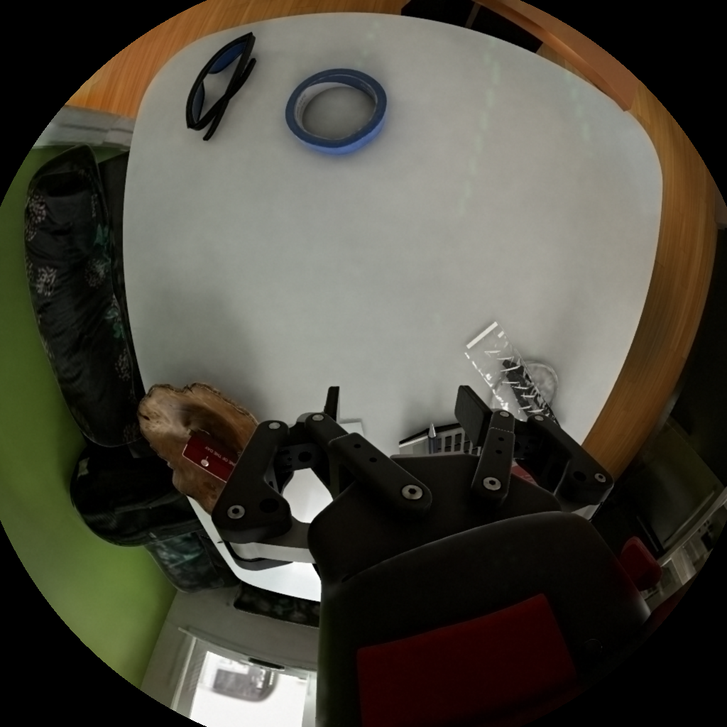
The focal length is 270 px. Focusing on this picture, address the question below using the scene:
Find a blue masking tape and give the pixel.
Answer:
[348, 76]

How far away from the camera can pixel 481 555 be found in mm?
32

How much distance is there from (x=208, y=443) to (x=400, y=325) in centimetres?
32.4

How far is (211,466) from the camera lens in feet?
1.114

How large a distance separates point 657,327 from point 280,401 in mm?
1936

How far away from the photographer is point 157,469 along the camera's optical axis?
2.058 feet

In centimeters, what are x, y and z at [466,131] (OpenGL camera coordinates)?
(10.4, 23.4, -19.1)

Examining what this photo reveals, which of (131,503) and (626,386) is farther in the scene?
(626,386)

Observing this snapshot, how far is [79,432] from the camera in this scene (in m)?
0.553

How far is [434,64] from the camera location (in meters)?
0.154

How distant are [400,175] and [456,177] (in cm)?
5.7

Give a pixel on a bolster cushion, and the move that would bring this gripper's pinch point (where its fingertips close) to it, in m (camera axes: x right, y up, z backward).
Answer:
[76, 250], offset (-0.740, 0.301, -0.192)

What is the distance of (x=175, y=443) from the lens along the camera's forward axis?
1.172 feet

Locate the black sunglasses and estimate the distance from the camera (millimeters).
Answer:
(193, 123), 169 millimeters

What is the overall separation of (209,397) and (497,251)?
14.43 inches

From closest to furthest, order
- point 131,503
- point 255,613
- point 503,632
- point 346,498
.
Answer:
point 503,632, point 346,498, point 131,503, point 255,613

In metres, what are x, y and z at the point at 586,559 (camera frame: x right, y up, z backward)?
(0.037, -0.032, -0.025)

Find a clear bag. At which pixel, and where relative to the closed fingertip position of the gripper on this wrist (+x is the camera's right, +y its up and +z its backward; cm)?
[526, 393], offset (18.2, -1.8, -12.8)

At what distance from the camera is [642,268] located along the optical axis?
21.9 cm

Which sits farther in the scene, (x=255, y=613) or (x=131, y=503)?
(x=255, y=613)

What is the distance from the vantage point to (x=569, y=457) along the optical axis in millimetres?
84
